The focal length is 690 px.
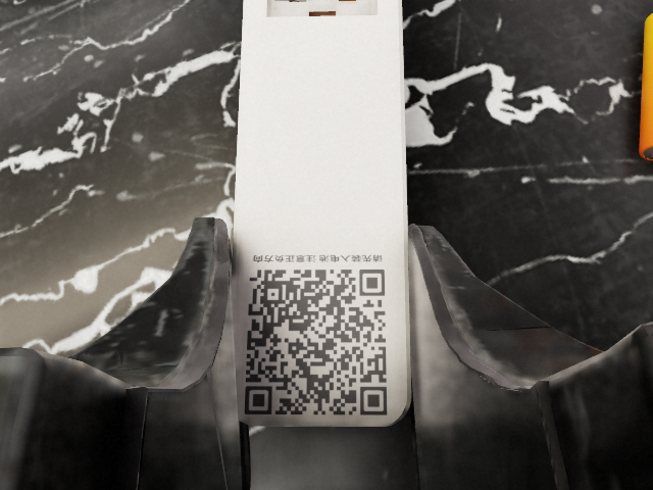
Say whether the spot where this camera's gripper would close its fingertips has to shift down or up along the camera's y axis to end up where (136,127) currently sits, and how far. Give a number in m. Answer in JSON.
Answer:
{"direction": "up", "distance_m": 0.027}

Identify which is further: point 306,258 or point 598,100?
point 598,100

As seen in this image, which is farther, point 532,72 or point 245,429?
point 532,72

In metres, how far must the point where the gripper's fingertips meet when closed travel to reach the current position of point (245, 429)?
0.045

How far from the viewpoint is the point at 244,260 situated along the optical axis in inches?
5.36

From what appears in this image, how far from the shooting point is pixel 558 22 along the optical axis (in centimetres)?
20.6

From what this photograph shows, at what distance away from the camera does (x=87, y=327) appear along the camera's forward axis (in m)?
0.180

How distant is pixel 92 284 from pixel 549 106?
13.6cm

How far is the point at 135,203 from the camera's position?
0.627ft

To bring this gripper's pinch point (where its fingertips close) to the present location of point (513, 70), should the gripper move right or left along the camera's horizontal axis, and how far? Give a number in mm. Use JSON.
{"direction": "right", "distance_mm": 56}

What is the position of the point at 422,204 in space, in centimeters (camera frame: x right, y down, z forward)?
(2.6, -1.1, 18.8)

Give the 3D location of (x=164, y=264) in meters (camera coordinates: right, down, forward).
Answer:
(-0.043, 0.005, 0.185)

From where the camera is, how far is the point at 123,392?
0.158 feet

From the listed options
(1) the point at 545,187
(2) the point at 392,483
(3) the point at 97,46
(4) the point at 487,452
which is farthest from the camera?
(3) the point at 97,46

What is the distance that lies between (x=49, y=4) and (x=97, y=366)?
6.82 inches

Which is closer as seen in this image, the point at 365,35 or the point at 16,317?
the point at 365,35

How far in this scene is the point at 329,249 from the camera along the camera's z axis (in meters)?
0.136

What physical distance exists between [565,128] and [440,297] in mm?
114

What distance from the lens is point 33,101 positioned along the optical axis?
0.203 meters

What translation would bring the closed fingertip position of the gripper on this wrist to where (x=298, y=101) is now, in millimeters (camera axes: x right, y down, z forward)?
(-5, -24, 3)

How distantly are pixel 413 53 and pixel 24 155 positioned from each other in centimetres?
11.6

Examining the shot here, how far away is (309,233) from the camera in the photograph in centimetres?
13.7

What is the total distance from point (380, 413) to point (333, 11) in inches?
3.46

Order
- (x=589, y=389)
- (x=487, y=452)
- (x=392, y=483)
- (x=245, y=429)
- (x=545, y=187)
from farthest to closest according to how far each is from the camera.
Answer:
1. (x=545, y=187)
2. (x=392, y=483)
3. (x=245, y=429)
4. (x=487, y=452)
5. (x=589, y=389)

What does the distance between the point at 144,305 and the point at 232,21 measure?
13.7 cm

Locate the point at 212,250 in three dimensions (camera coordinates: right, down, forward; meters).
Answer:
(-0.020, 0.001, 0.119)

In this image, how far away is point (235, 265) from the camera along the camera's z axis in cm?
13.6
